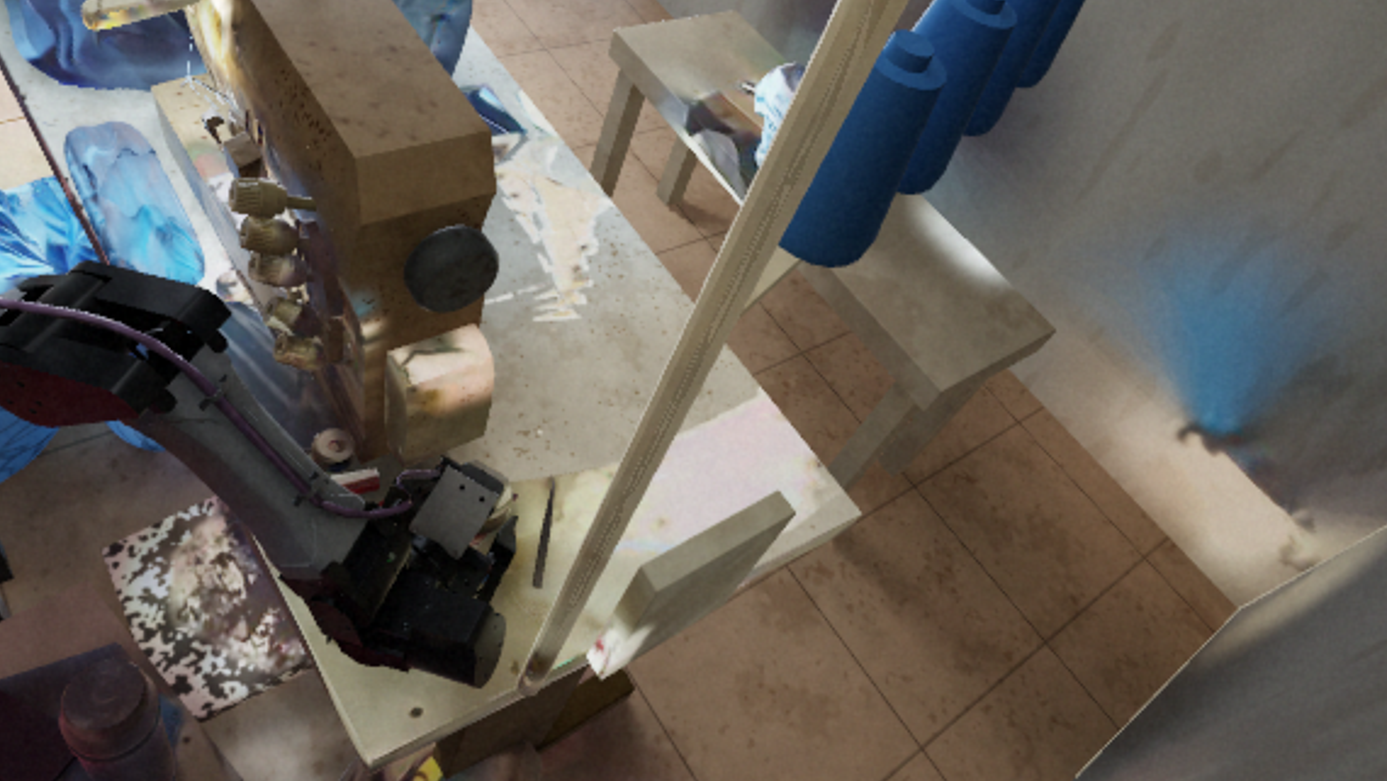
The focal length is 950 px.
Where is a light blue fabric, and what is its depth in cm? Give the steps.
Pixel: (169, 249)
Opposite edges: (92, 227), (173, 187)
Apparent size = √((173 − 92)² + (227 − 187)²) = 90 px
Actual size ≈ 9.7 cm
Distance = focal length × actual size ÷ apparent size = 950 × 9.7 ÷ 90 = 102.4 cm
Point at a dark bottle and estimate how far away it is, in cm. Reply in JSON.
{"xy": [137, 770], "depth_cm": 84.7}
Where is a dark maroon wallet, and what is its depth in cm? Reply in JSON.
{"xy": [13, 728], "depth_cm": 93.5}
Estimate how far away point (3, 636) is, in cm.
100.3
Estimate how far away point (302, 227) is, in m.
0.75
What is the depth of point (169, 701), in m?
1.00
